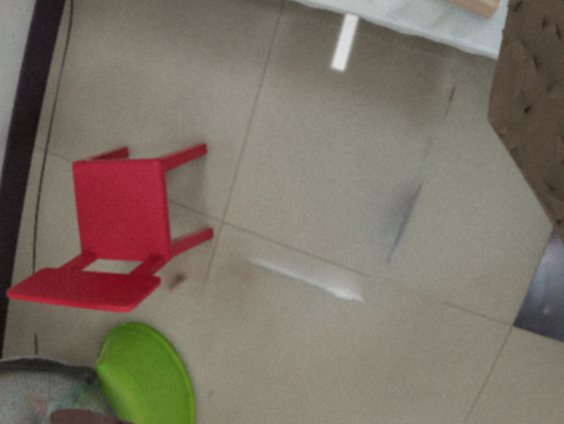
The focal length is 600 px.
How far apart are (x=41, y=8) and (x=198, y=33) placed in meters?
0.453

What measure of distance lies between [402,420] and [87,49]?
135.2 cm

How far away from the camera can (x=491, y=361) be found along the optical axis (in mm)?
1461

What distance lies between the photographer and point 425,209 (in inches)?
56.13

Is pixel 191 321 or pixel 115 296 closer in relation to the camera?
pixel 115 296

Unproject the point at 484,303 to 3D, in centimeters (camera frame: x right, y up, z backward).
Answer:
(50.7, -23.7, -143.5)

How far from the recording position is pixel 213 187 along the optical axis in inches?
61.32

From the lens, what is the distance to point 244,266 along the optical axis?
5.189 feet

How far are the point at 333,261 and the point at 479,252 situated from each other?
366 mm

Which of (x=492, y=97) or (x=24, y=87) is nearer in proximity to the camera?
(x=492, y=97)

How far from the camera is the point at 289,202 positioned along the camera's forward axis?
151.1 centimetres

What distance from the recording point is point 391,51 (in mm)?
1366

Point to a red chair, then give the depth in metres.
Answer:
[140, 214], 1.339 metres

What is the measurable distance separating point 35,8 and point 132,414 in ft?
3.795

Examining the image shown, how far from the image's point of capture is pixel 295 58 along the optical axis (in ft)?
4.688

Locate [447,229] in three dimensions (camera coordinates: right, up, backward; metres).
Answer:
(0.402, -0.048, -1.422)

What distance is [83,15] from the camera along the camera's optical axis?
155.3 cm
